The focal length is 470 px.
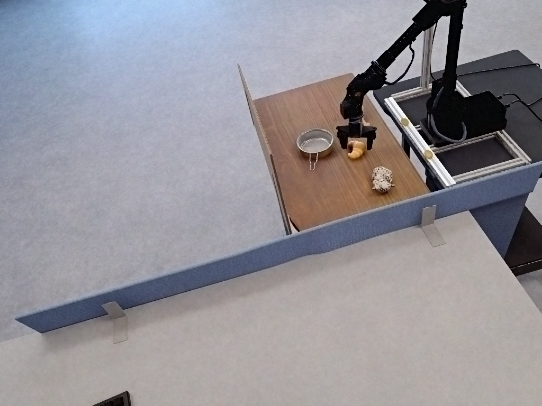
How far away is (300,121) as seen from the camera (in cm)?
138.3

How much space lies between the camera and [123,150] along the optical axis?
262.3 cm

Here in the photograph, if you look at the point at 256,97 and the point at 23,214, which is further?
the point at 256,97

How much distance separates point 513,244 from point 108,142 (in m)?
2.129

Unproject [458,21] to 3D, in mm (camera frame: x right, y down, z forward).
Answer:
(422, -409, 1055)

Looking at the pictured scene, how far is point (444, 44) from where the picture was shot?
9.059 feet

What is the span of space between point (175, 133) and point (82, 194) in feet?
1.970

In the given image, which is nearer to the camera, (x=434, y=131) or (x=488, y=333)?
(x=488, y=333)

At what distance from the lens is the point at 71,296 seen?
6.568ft

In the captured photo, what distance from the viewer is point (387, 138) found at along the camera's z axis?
127.0 cm

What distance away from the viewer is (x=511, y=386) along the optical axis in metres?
0.787

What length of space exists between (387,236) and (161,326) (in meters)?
0.524

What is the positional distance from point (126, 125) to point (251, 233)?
1.216 metres

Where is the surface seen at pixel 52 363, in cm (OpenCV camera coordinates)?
(-45.2, 33.2, 97.0)

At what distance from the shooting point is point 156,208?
226.7 cm

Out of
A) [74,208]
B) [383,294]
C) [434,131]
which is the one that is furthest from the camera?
[74,208]

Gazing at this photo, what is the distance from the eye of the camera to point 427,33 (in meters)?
1.305
